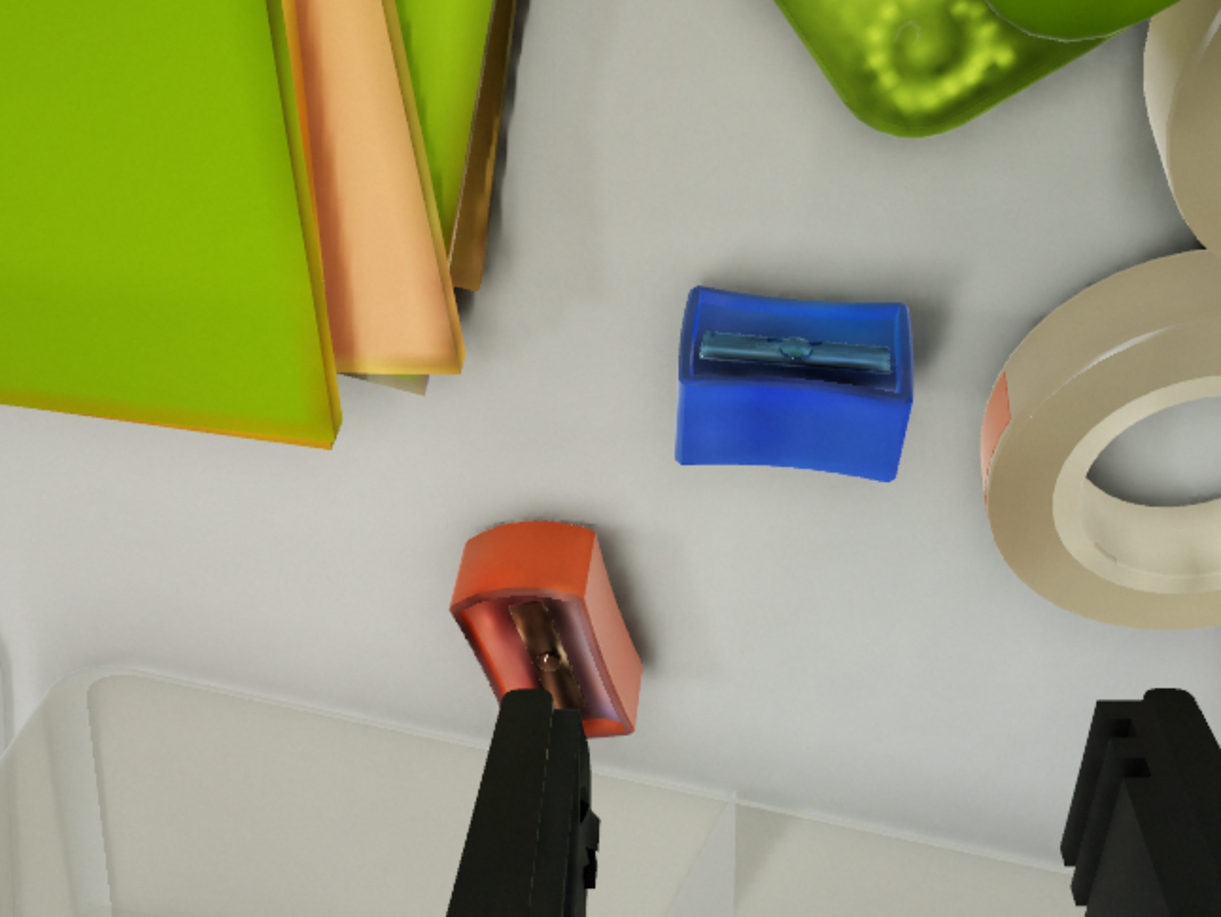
> nearer the camera? the red sharpener located at (554, 626) or the tape roll located at (1029, 454)
A) the tape roll
B) the red sharpener
A
> Does the small blue sharpener located at (796, 390) measure less than 5 cm from side to side?
A) Yes
B) No
A
> How far is the small blue sharpener located at (796, 390) from me, looking through this camera?
A) 29.7 cm
B) 14.8 cm
B
